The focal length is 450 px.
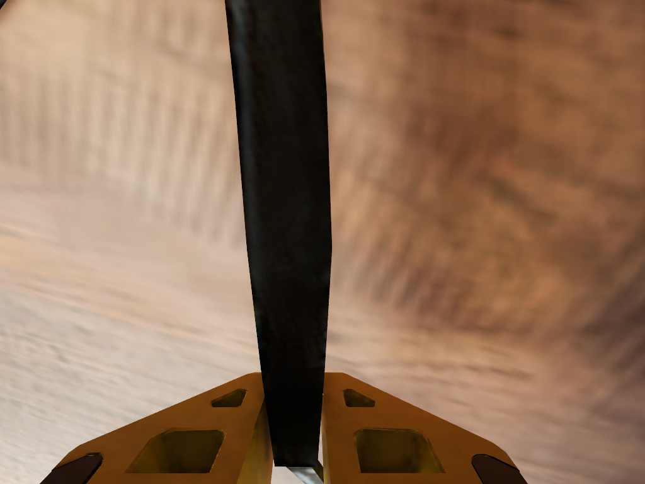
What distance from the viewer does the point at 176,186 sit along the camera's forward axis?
0.322 feet

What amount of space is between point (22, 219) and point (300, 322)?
0.087 meters

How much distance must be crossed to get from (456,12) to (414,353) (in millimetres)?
71

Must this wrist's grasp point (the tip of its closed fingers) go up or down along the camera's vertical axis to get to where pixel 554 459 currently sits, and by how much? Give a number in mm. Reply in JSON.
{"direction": "down", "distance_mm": 23}

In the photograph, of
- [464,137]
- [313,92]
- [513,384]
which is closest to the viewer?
[313,92]

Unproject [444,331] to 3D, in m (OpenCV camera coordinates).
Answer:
(0.027, 0.020, 0.100)

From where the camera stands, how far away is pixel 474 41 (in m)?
0.071

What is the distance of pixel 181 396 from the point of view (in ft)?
0.444

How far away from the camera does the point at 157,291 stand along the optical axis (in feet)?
0.380

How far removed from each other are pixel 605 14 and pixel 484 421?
0.295 feet

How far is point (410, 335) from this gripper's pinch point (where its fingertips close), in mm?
29

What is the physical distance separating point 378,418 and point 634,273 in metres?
0.055

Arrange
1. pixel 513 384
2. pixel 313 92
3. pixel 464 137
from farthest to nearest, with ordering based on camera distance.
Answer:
pixel 513 384 → pixel 464 137 → pixel 313 92

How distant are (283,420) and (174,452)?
0.019 meters

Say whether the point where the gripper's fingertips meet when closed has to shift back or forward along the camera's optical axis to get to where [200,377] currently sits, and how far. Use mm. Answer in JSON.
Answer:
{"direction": "forward", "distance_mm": 35}

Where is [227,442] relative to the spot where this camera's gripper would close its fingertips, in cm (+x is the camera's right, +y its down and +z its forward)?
(-0.9, -0.2, -2.8)

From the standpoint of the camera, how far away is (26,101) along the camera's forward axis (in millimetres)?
97

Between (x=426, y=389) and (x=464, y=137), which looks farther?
(x=426, y=389)

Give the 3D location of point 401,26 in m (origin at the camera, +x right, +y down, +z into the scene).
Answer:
(0.013, -0.035, 0.073)

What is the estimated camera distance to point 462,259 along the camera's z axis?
0.296 ft

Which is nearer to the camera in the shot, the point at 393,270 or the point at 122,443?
the point at 122,443

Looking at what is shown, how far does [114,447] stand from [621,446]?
0.108 metres

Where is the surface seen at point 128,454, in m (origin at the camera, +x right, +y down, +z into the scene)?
(-0.027, 0.030, 0.063)

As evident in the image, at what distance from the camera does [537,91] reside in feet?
0.238

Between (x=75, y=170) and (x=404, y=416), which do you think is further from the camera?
(x=75, y=170)

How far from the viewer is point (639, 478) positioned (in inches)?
4.23

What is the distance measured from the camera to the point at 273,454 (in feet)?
0.271
